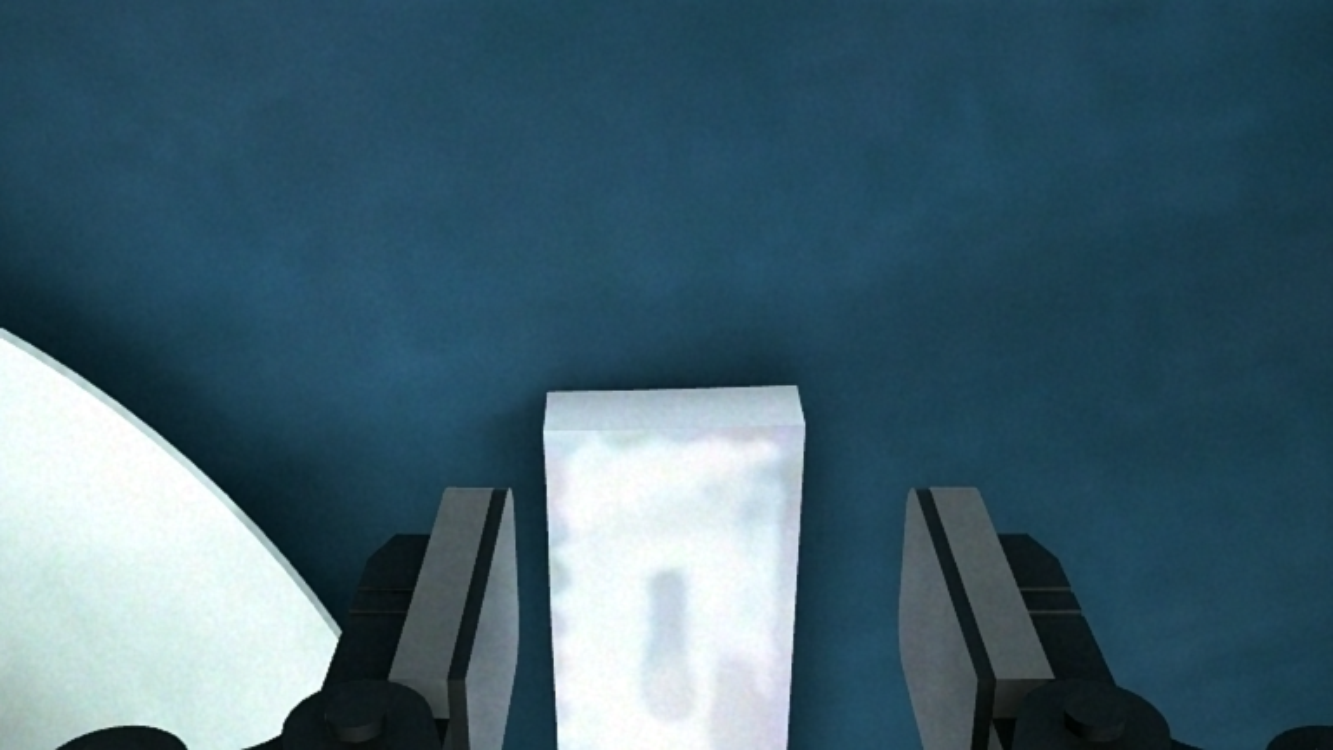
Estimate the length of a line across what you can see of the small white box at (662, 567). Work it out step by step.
Actual size ≈ 3.0 cm
Endpoints: (550, 567), (796, 567)
Size in the image = 796 - 550 = 246 px
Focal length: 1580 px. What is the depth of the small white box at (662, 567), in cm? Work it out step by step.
Depth = focal length · actual size / size in the image = 1580 · 3.0 / 246 = 19.3 cm
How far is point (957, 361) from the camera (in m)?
0.20
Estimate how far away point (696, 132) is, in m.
0.18
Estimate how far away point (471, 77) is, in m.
0.18
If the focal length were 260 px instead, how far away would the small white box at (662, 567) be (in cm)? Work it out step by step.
Depth = focal length · actual size / size in the image = 260 · 3.0 / 246 = 3.2 cm
